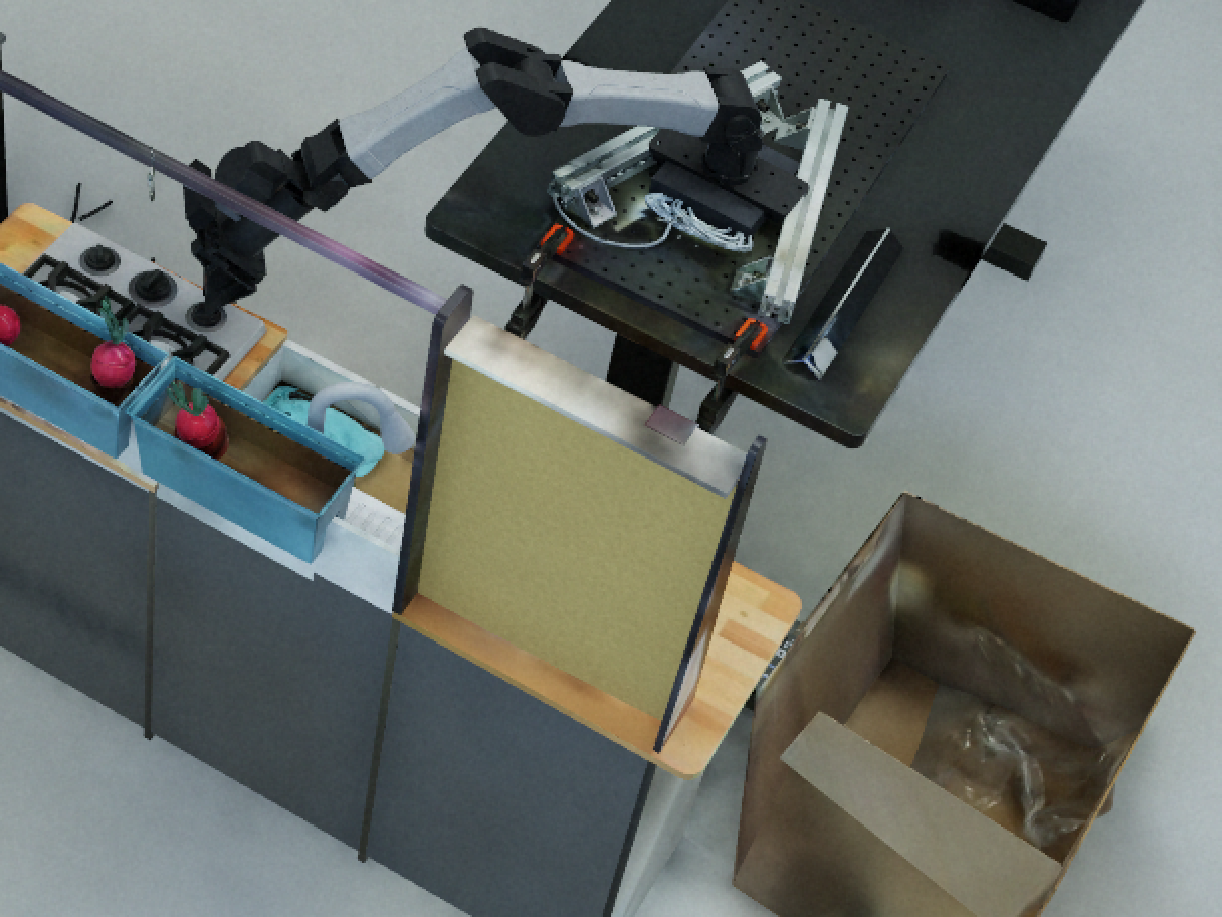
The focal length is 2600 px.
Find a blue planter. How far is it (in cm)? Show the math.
Pixel: (270, 463)
Edge pixels: (132, 402), (345, 514)
Apparent size = sqrt((345 - 132)^2 + (514 - 402)^2) = 241 px
Real size ≈ 27.2 cm
Distance from the camera = focal length * real size / apparent size = 2600 * 27.2 / 241 = 293.4 cm
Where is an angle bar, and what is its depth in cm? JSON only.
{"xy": [877, 262], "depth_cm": 320.2}
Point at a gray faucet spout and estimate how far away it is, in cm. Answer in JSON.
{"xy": [342, 391], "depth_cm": 290.5}
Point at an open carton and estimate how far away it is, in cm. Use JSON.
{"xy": [804, 813], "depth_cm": 330.7}
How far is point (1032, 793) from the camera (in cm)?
354.2
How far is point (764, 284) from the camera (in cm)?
312.0
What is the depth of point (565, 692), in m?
2.927
